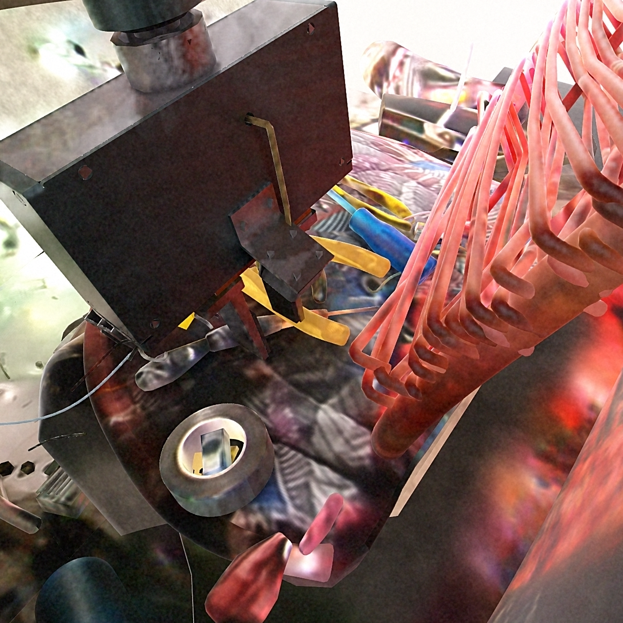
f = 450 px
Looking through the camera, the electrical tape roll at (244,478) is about 9.2 in away.
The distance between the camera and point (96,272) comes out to 6.3 in.
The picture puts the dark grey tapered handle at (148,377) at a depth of 11.8 in.
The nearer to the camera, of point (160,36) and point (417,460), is point (160,36).
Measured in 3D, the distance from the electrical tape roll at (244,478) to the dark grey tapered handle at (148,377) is 4.2 in.
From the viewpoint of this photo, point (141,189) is 6.3 in away.
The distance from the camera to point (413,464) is 11.5 in.
